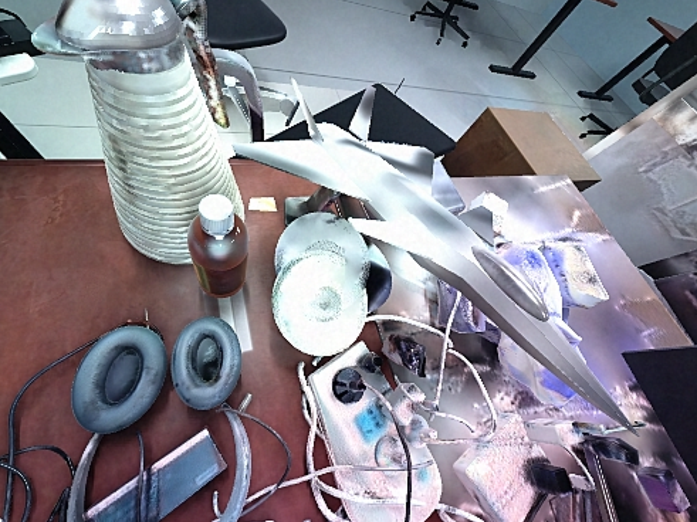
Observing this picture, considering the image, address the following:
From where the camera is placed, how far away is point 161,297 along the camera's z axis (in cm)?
32.6

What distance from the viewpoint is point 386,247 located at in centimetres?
49.5

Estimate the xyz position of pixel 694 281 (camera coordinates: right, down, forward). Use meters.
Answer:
(1.078, 0.061, 0.977)

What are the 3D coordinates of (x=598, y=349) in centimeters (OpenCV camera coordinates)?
(47.0, 16.8, 57.7)

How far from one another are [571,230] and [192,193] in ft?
2.753

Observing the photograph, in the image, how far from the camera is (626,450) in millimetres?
420

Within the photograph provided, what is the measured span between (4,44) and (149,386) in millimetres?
603

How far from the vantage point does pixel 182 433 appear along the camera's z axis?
0.282 metres

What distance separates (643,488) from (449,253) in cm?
60.2

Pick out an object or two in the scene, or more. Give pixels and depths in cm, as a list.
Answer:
- white disc (325, 295): 31.3 cm
- model aircraft (412, 209): 20.7 cm
- power bank (172, 485): 24.2 cm
- white ribbed cone (178, 131): 22.3 cm

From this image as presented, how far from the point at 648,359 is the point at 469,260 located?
348 mm

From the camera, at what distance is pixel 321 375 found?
1.083 feet

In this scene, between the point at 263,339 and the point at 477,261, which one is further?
the point at 263,339

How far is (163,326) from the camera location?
31.5 cm

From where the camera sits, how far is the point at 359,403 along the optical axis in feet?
1.092

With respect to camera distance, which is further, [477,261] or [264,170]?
[264,170]

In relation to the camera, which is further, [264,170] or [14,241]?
[264,170]

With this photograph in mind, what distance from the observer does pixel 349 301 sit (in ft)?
1.068
